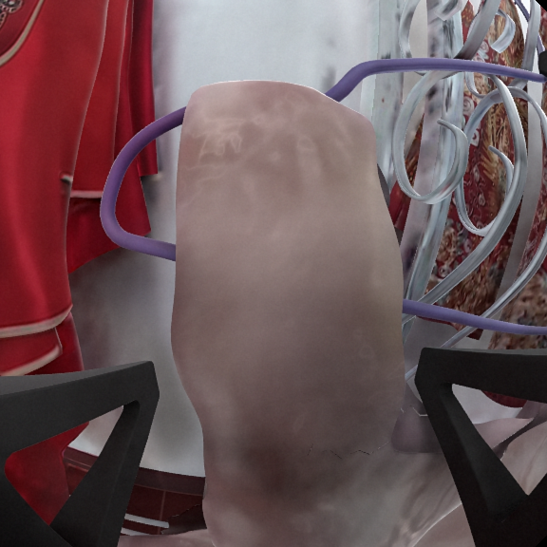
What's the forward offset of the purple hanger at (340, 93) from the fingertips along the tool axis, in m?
0.007 m

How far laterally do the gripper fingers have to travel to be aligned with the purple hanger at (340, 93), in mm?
right 15 mm

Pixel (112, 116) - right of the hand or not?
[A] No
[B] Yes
A

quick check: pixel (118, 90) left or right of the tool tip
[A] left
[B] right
A

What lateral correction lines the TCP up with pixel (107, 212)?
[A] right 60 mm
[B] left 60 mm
B

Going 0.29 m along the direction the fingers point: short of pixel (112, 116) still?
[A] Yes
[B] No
B

